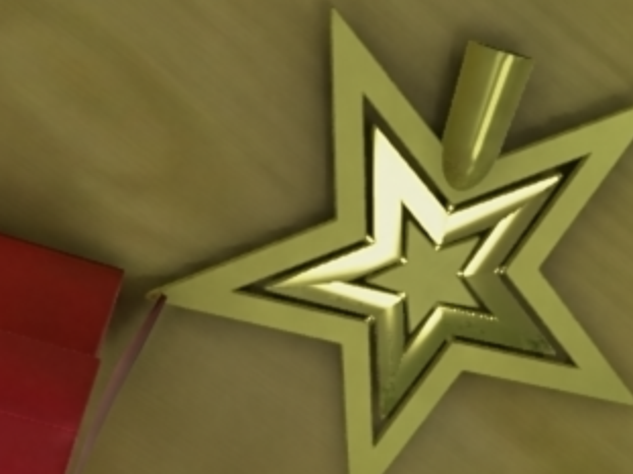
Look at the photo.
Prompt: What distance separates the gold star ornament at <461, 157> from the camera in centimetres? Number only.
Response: 25.0

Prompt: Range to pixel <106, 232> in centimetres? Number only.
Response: 26.2

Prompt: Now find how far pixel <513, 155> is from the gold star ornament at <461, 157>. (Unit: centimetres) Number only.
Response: 1.7

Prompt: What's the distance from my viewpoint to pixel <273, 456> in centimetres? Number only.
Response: 28.5

